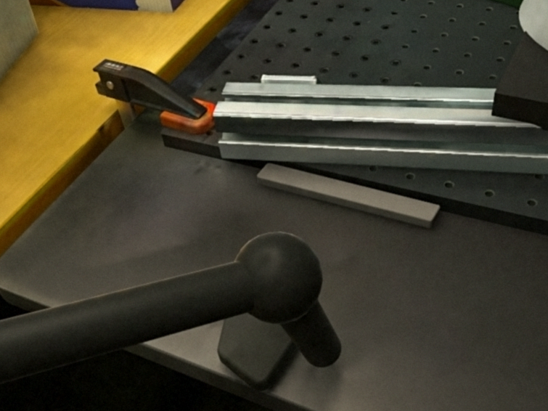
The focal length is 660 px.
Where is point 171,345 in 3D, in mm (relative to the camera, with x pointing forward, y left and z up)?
(377, 58, -79)

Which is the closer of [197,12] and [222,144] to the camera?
[222,144]

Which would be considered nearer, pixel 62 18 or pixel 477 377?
pixel 477 377

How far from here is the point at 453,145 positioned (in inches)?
17.08

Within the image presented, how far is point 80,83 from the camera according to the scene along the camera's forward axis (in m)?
0.590

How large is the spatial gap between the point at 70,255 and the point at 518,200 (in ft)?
0.944

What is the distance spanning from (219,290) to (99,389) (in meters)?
1.065

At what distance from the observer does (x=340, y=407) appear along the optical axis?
0.339 m

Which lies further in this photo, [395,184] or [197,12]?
[197,12]

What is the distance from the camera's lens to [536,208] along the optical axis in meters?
0.405

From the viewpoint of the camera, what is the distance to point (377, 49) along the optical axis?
552 millimetres

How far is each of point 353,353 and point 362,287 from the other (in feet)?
0.148

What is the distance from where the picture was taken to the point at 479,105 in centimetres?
43.1

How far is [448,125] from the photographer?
412 millimetres

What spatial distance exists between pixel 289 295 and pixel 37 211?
1.028 feet

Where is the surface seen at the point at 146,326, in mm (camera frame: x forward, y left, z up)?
(229, 44, -42)

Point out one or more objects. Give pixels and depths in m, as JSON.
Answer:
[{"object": "long grey bar", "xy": [288, 175], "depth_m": 0.457}]

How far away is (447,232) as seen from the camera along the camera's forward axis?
0.415 m
